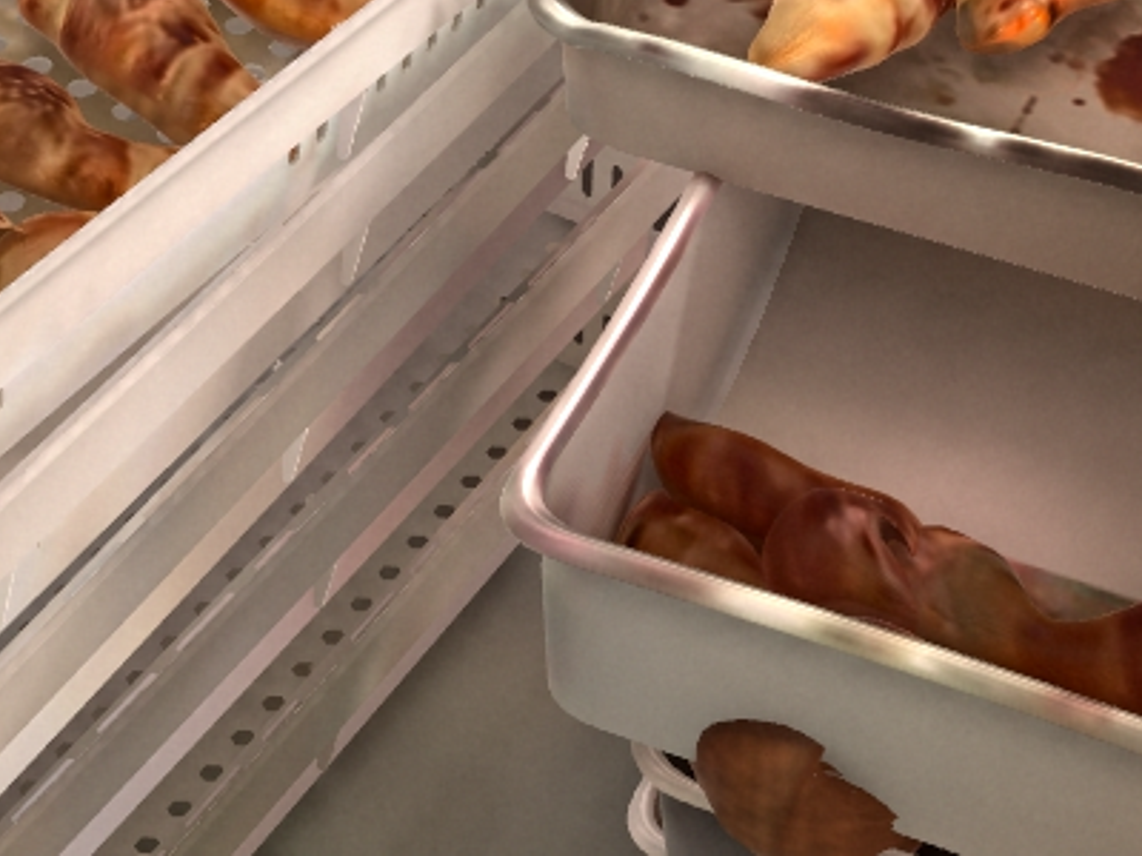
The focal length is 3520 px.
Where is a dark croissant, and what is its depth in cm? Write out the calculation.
Pixel: (846, 535)
Edge pixels: (654, 467), (907, 577)
Apparent span = sqrt((907 - 654)^2 + (577 - 467)^2) = 276 px
Physical span ≈ 6.8 cm
Distance = focal length * physical span / apparent span = 3520 * 6.8 / 276 = 86.7 cm
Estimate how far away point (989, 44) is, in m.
0.916
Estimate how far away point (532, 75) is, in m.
1.056
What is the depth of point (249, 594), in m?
0.957
